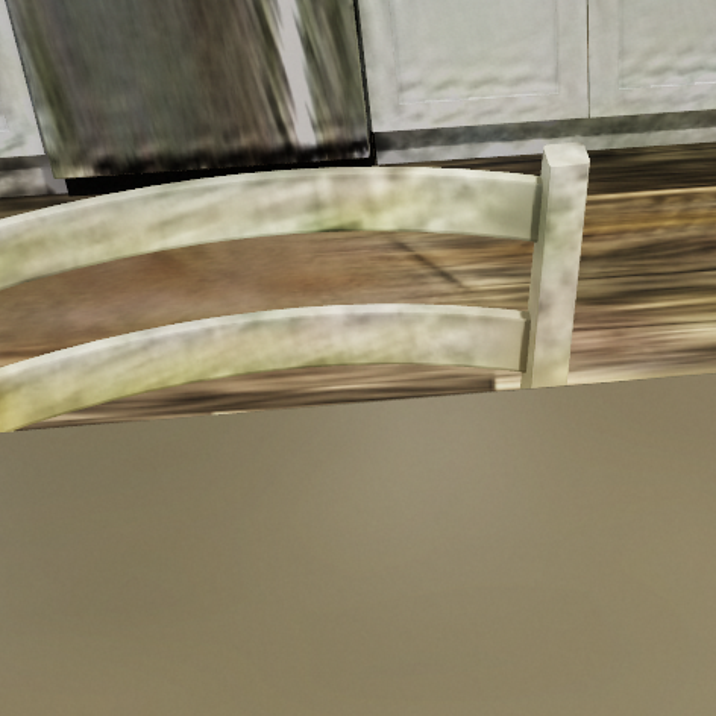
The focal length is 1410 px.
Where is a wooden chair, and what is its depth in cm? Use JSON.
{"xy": [434, 196], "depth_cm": 93.4}
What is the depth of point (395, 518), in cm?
68.4
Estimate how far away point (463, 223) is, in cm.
94.0
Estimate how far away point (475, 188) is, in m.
0.925
